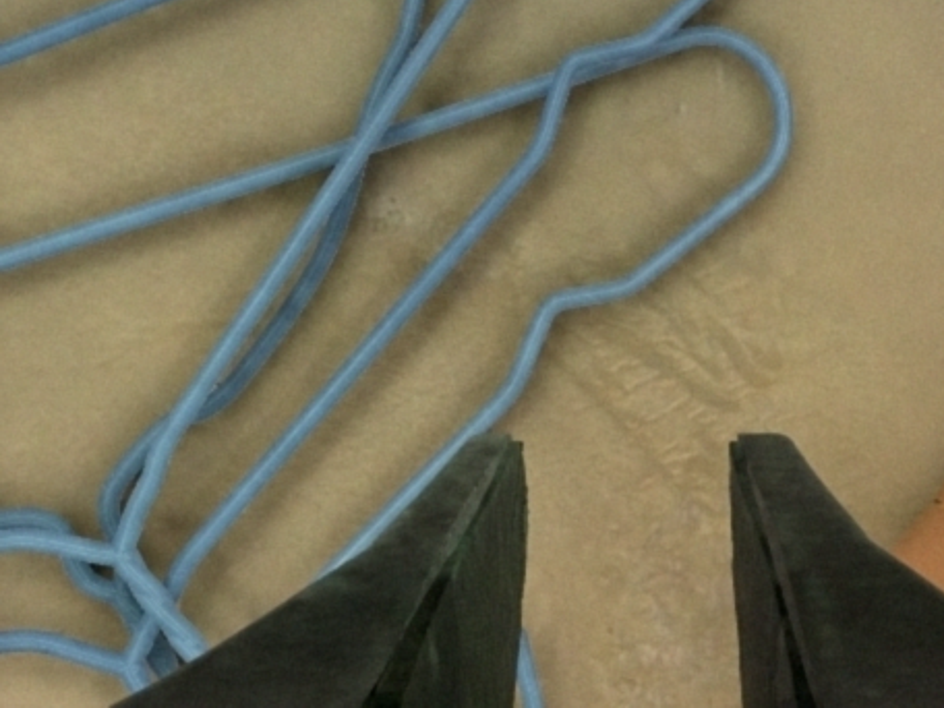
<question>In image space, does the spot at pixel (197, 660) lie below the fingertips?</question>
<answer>Yes</answer>
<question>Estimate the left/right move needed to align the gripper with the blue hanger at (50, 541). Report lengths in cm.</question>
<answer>Left by 11.5 cm</answer>
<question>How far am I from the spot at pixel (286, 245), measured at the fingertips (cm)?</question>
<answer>17.7 cm</answer>
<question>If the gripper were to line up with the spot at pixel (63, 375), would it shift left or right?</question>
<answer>Left</answer>
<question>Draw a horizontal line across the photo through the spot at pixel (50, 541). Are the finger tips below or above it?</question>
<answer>Above</answer>
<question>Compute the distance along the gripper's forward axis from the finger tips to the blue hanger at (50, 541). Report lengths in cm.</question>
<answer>6.9 cm</answer>
